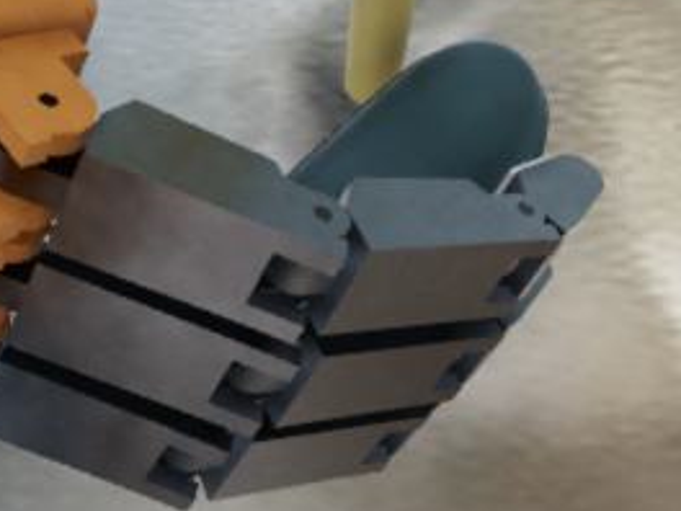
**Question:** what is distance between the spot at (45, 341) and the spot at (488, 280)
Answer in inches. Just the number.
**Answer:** 4.4

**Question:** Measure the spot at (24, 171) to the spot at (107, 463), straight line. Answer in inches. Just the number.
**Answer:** 3.9

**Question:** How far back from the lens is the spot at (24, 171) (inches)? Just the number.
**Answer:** 11.8

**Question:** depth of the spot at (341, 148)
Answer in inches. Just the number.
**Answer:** 19.3

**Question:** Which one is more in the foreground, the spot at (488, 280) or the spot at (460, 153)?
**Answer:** spot at (488, 280)

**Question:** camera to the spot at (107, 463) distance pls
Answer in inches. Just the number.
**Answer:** 14.2

